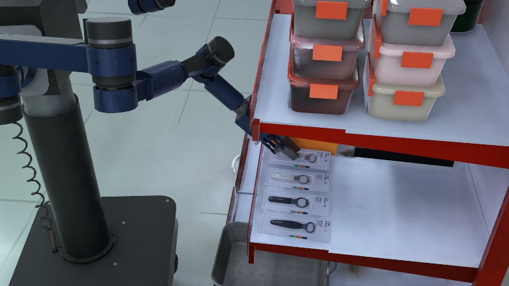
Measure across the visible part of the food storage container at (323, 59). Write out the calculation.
Physical size ≈ 12.7 cm
Opposite edges: (290, 43), (363, 49)
Size in pixels = √((363 − 290)² + (49 − 43)²) = 73 px
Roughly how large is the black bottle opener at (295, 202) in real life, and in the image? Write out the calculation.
Physical size ≈ 16.1 cm
Opposite edges: (262, 199), (329, 206)
Size in pixels = √((329 − 262)² + (206 − 199)²) = 67 px
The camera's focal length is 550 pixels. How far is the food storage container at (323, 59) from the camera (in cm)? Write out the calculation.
Distance from the camera = focal length × physical size / size in pixels = 550 × 12.7 / 73 = 95.7 cm
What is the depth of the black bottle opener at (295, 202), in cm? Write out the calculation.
Distance from the camera = focal length × physical size / size in pixels = 550 × 16.1 / 67 = 132.2 cm
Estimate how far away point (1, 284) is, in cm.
228.5
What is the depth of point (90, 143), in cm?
304.6
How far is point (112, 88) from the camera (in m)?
0.936
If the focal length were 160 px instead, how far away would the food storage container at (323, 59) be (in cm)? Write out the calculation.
Distance from the camera = focal length × physical size / size in pixels = 160 × 12.7 / 73 = 27.8 cm
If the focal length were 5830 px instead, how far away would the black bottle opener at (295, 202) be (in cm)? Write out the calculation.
Distance from the camera = focal length × physical size / size in pixels = 5830 × 16.1 / 67 = 1400.9 cm
